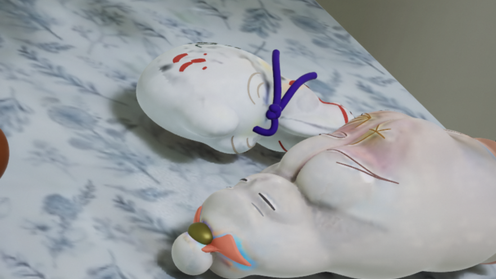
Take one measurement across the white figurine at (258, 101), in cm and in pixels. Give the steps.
Physical span ≈ 13.2 cm
Endpoints: (136, 88), (350, 112)
Span in the image = √((350 - 136)² + (112 - 88)²) = 215 px
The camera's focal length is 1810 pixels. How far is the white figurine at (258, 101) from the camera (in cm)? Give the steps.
Distance = focal length × physical span / span in the image = 1810 × 13.2 / 215 = 111.1 cm
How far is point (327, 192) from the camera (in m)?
0.962
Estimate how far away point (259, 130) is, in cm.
107.7
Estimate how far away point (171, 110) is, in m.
1.062
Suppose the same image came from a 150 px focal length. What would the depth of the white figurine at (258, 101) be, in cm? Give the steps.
Distance = focal length × physical span / span in the image = 150 × 13.2 / 215 = 9.2 cm
